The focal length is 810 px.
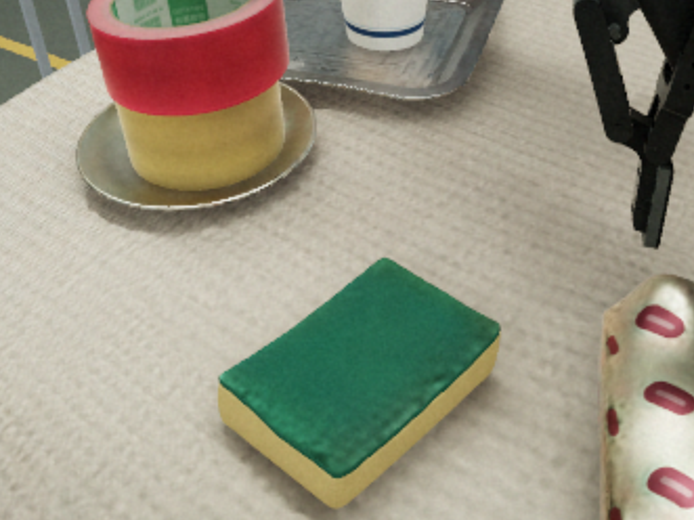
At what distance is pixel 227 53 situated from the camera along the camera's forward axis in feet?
1.230

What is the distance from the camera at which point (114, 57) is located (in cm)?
37.8

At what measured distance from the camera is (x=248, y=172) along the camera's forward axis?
1.428ft

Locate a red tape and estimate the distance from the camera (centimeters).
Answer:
(233, 28), 36.9 centimeters

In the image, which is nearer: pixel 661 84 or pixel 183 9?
pixel 661 84

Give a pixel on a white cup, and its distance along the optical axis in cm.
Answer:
(376, 13), 51.2 cm

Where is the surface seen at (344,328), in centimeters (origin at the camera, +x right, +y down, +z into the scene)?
(-0.1, 2.7, 32.4)

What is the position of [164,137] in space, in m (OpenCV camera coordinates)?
(-0.093, -0.064, 0.408)

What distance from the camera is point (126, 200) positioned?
421 millimetres

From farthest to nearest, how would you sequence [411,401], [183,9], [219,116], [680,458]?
[183,9] → [219,116] → [411,401] → [680,458]

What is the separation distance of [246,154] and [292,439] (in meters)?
0.190

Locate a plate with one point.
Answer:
(116, 183)

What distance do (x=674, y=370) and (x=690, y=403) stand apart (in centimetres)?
1.7

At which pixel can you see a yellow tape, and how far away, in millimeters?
(210, 139), 410 millimeters

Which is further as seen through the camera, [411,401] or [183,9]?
[183,9]

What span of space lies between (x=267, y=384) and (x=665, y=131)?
0.186 meters

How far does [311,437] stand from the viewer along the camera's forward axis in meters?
0.283

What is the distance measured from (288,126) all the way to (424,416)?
0.741ft

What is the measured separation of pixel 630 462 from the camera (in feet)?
0.867

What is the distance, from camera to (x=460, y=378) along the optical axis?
1.019ft

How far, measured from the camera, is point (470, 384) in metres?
0.324
